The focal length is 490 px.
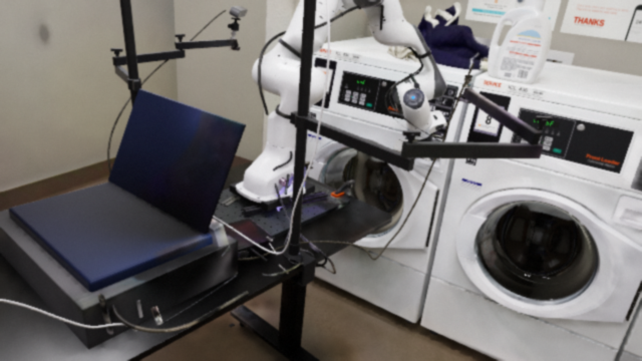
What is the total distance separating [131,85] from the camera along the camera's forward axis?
4.291 ft

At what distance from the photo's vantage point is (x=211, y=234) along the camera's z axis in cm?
109.2

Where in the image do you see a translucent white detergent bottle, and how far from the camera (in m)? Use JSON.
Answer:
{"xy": [514, 66], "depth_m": 1.637}

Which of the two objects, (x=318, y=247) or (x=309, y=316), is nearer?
(x=318, y=247)

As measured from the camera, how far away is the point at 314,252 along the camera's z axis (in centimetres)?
128.8

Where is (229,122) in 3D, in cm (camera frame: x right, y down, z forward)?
(-20.4, -12.8, 108.2)

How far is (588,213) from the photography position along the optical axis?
157.1 cm

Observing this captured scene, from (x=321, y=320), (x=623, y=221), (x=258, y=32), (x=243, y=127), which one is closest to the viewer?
(x=243, y=127)

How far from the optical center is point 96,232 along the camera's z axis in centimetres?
106.7

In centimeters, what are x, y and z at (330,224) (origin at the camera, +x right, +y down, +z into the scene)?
(2.8, 12.9, 143.3)

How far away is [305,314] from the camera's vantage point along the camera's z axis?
2.18 meters

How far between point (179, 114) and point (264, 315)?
1.24 metres

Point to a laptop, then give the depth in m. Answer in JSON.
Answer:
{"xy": [140, 198], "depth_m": 1.213}

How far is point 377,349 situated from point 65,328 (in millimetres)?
1356

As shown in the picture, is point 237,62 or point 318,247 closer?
point 318,247

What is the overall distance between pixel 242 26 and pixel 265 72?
6.159 ft

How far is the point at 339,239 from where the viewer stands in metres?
1.36

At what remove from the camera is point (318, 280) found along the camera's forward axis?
7.955 ft

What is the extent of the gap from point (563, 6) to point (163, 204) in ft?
6.38
